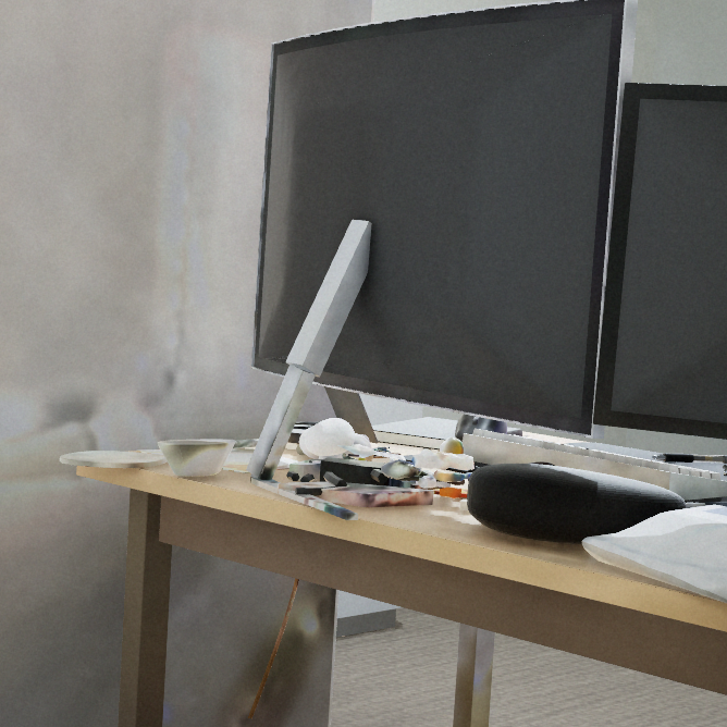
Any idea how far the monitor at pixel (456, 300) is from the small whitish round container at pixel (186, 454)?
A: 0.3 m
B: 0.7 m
A
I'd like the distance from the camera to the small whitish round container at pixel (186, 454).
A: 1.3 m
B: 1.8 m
B
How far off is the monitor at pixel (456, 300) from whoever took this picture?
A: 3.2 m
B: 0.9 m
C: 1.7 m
C
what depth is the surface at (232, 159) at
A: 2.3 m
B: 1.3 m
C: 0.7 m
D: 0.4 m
A
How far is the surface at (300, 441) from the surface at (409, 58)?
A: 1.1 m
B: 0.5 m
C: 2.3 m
B
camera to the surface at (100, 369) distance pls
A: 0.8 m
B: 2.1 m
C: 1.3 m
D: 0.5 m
B
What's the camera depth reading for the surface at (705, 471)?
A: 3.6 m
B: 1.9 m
B
